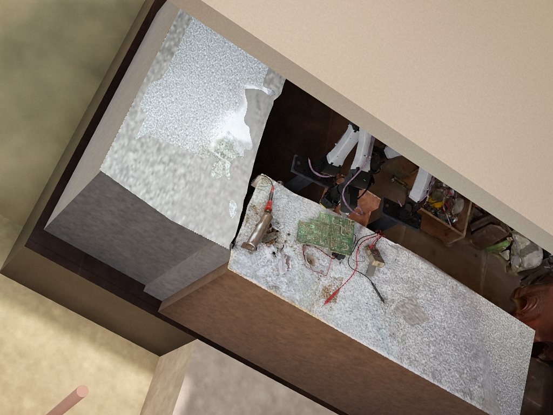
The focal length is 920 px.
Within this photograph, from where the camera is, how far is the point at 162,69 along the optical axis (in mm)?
3703

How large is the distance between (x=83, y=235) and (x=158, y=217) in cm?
51.6

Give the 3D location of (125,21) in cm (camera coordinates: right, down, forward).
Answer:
(-83.8, -103.0, 511.6)

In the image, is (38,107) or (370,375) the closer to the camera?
(370,375)

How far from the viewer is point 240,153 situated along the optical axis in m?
3.75

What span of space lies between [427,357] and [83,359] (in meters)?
1.63

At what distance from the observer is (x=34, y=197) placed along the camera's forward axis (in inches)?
177.92

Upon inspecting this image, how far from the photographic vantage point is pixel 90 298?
13.840 feet

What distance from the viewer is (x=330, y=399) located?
4.40 meters

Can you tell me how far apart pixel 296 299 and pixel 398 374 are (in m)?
0.62

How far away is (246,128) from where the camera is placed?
150.27 inches

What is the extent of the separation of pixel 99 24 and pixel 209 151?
1.70 m

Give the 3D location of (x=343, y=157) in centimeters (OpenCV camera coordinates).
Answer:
(27.0, -20.2, 372.5)

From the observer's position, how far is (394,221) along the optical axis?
160.82 inches

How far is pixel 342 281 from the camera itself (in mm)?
3782

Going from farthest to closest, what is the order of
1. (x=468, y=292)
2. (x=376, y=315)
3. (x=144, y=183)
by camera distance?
(x=468, y=292), (x=376, y=315), (x=144, y=183)

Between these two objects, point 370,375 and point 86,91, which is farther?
point 86,91
